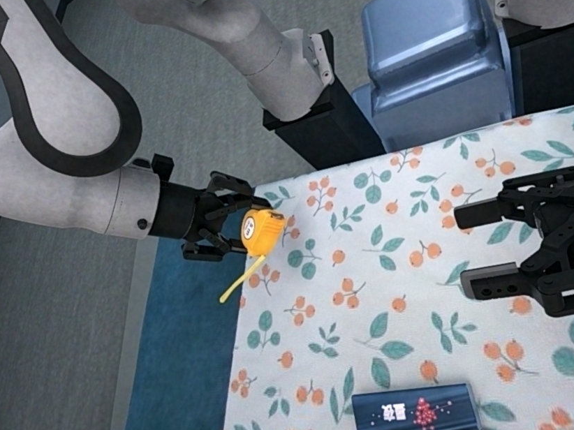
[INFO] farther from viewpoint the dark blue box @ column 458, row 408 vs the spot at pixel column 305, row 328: the spot at pixel column 305, row 328
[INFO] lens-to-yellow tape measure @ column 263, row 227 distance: 54.6 centimetres
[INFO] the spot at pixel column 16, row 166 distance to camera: 40.2 centimetres
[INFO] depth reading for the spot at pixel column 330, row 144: 89.8 centimetres
